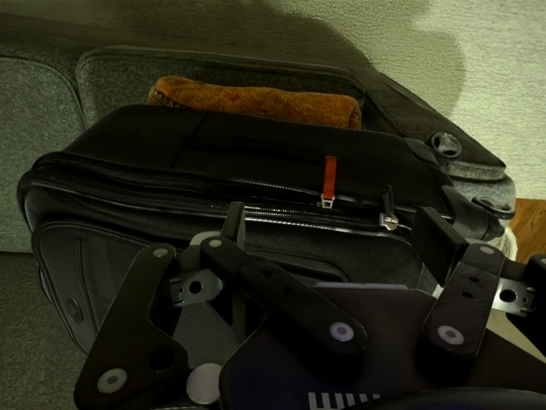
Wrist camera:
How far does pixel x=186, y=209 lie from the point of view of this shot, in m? 0.315
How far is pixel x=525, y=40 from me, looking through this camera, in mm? 959
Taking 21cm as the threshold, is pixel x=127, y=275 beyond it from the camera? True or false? False
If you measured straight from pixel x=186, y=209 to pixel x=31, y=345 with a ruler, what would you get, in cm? 76.1
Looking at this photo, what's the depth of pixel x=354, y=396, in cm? 6.6
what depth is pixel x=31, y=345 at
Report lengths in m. 0.767
